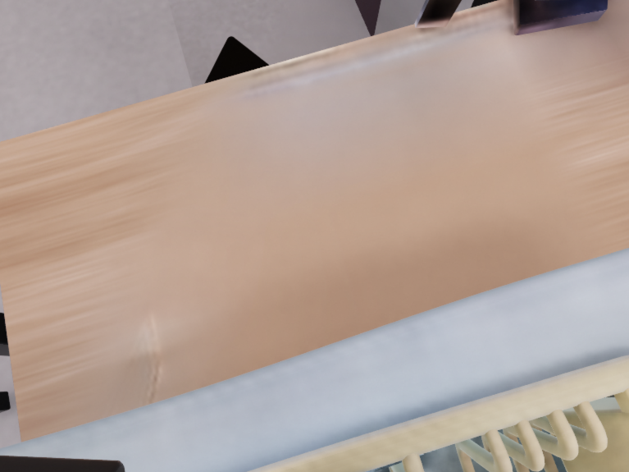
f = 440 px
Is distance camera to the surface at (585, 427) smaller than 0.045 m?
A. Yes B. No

B

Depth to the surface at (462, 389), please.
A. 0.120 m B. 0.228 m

A

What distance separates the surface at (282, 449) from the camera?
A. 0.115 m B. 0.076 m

A

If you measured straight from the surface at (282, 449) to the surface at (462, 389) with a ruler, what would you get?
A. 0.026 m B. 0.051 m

B

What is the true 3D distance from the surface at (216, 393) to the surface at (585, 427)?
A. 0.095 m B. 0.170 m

A

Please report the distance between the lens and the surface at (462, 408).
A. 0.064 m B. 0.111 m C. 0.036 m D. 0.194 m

B

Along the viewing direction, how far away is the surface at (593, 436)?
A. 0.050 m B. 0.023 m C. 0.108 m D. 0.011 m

C

